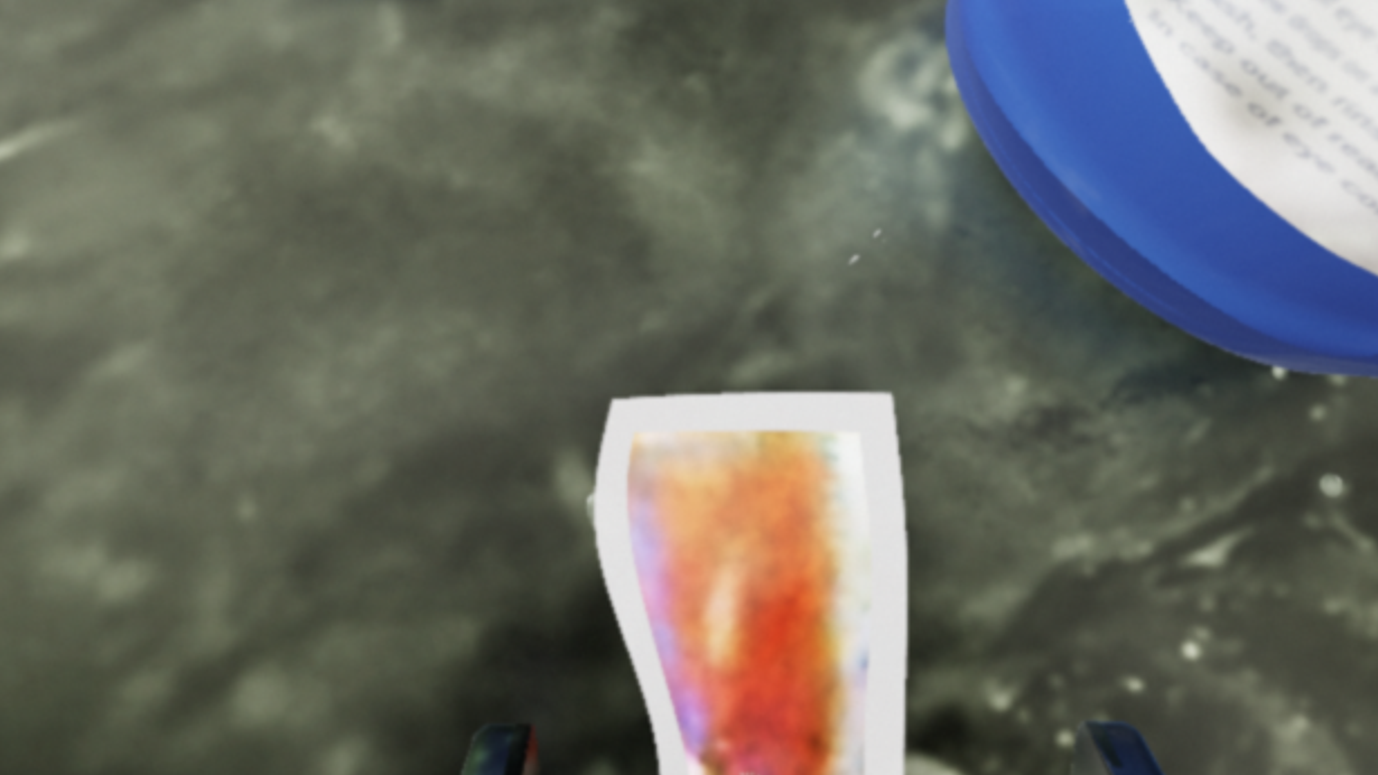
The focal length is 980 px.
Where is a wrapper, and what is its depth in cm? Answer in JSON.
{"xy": [780, 668], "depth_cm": 14.2}
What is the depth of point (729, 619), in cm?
14.3
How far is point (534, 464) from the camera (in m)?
0.153
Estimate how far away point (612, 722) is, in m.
0.146
